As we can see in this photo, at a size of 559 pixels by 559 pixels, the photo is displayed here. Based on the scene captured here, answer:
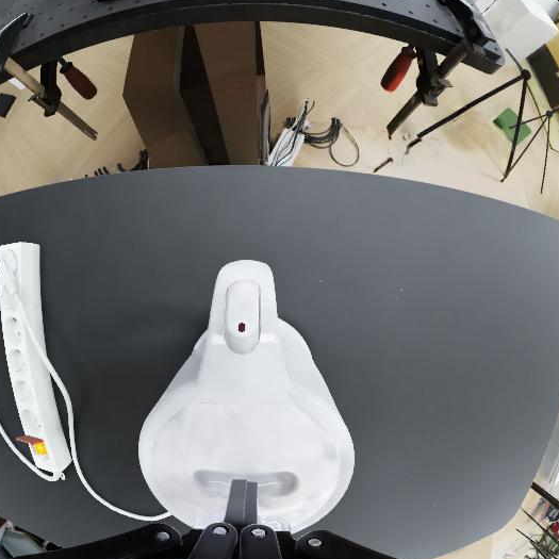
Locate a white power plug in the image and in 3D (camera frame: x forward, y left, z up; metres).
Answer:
(6, 274), at (0.228, 0.315, 0.011)

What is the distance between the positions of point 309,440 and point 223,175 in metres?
0.275

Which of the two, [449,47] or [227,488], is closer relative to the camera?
[227,488]

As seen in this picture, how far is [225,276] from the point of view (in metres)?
0.149

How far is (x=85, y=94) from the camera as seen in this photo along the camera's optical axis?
32.7 cm

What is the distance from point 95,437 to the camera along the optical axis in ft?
0.957

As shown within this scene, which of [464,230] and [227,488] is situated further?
[464,230]

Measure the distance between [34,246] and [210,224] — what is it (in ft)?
0.785

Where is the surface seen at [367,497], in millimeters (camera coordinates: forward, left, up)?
(319, -134, -311)

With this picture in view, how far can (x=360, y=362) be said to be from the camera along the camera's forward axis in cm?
31.5

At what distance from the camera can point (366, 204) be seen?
0.315 m

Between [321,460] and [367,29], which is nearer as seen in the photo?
[321,460]

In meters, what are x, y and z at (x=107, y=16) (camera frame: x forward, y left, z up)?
(0.162, 0.162, 0.265)

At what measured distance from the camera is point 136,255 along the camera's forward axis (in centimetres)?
29.7

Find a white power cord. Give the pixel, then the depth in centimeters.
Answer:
(45,360), 22.9 centimeters

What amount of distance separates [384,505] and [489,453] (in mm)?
204

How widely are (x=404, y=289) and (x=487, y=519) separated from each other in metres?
0.572

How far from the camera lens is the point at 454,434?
32.8 cm

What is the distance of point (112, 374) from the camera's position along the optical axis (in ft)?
0.966

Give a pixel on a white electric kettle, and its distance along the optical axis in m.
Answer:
[273, 424], 0.128 m
